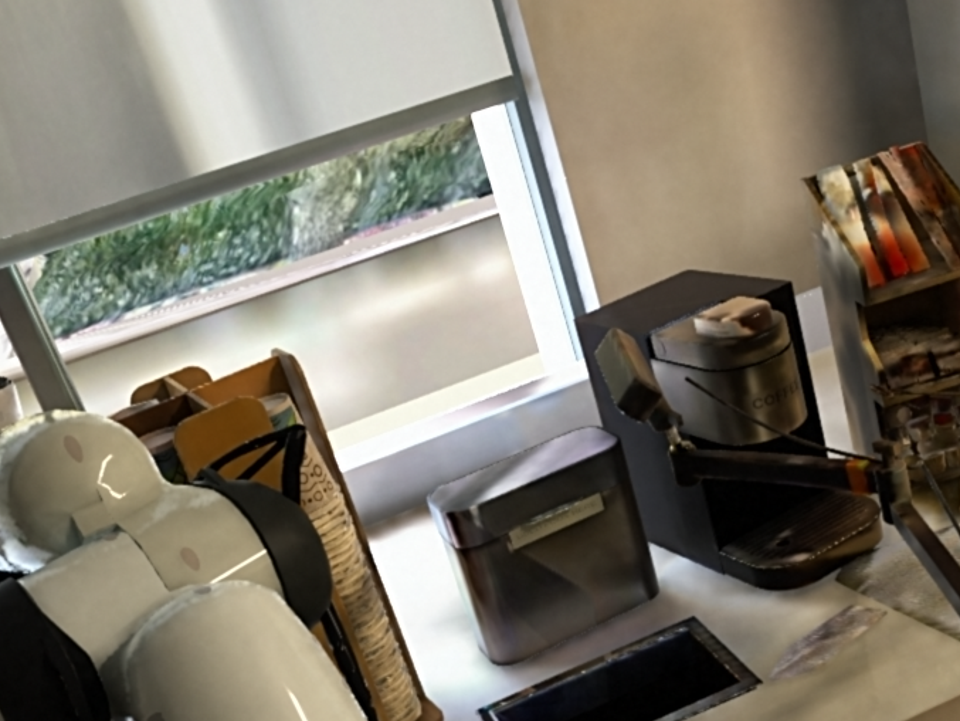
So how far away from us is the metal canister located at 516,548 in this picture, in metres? 1.49
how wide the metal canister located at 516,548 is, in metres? 0.24
